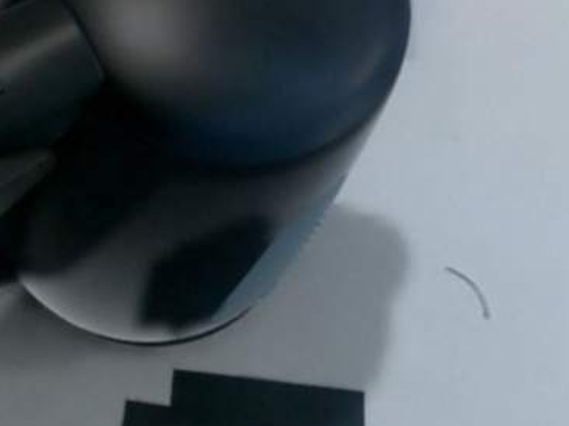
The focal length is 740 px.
I want the depth gap: how far behind pixel (150, 211) is pixel (50, 245)?
A: 4.7 inches B: 2.5 inches C: 1.3 inches D: 8.8 inches
C
Next, the distance between pixel (324, 278) and pixel (196, 384).
A: 6.1 inches B: 3.6 inches
B
is the camera less than 20 inches away from pixel (238, 275)
A: Yes B: No
A
delta depth pixel (110, 344) vs pixel (80, 214)?
A: 6.5 inches B: 11.6 inches
A
depth from camera for pixel (324, 278)
A: 5.3 inches B: 16.7 inches C: 29.8 inches D: 9.4 inches
B
Range to pixel (196, 384)?
A: 15.4 inches B: 8.9 inches C: 5.1 inches D: 26.9 inches
A
How far does pixel (110, 344) sit from pixel (50, 245)?
A: 9.4 inches B: 6.0 inches C: 14.7 inches
B
